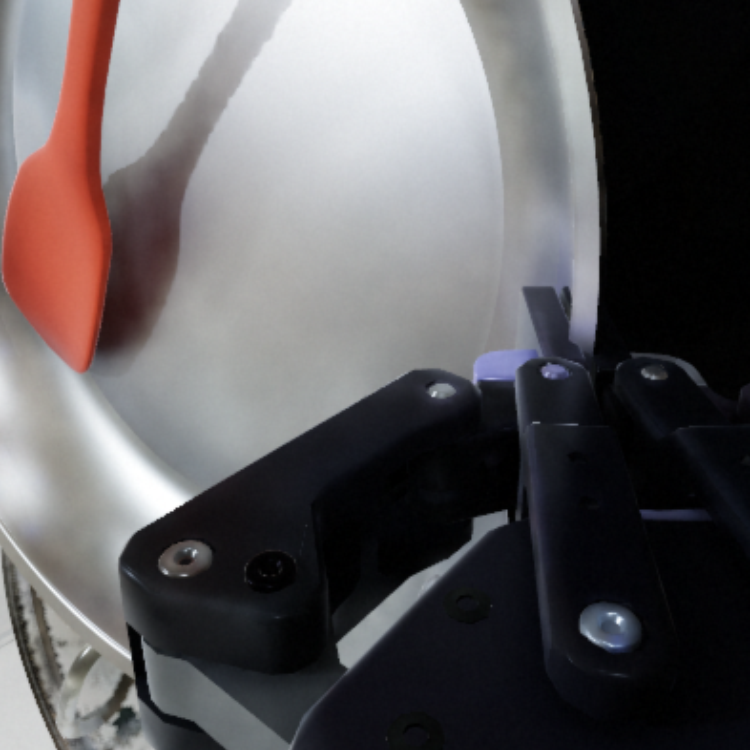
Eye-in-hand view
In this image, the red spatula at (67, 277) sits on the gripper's left.
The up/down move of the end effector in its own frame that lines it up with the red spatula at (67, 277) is 3.3 cm down.
